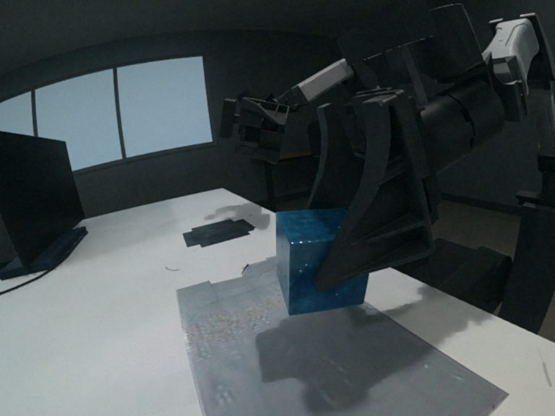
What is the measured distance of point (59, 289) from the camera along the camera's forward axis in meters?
0.340

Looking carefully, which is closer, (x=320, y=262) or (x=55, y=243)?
(x=320, y=262)

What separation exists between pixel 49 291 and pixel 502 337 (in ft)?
2.054

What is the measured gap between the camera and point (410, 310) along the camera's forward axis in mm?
233

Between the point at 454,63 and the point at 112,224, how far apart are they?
910 mm

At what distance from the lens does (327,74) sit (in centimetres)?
64.8

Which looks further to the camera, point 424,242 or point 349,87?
point 349,87

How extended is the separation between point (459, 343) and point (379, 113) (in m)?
0.202

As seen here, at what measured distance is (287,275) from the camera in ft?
0.562

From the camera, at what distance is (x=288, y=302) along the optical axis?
174mm

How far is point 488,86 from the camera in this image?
0.508ft

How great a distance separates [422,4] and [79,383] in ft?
1.286

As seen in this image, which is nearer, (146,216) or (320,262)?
(320,262)

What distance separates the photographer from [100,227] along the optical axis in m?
0.739

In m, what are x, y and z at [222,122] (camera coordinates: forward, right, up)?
(0.581, -0.125, 0.196)

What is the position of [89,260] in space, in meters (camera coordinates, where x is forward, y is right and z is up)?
(0.464, -0.403, -0.112)

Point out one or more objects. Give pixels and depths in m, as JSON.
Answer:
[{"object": "blue cube", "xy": [306, 233], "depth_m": 0.172}]

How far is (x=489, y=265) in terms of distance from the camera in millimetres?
543
